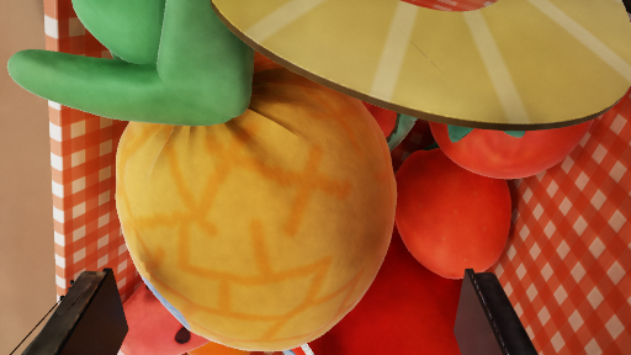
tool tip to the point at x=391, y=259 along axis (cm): 4.5
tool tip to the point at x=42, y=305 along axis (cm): 9.5
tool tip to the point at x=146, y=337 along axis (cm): 3.7
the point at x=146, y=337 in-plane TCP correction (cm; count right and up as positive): (-6.5, -7.0)
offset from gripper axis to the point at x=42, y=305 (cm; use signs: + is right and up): (-15.0, -10.8)
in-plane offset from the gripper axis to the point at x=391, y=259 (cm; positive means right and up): (3.7, -3.4)
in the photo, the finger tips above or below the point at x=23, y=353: above
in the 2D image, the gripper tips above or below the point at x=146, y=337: above
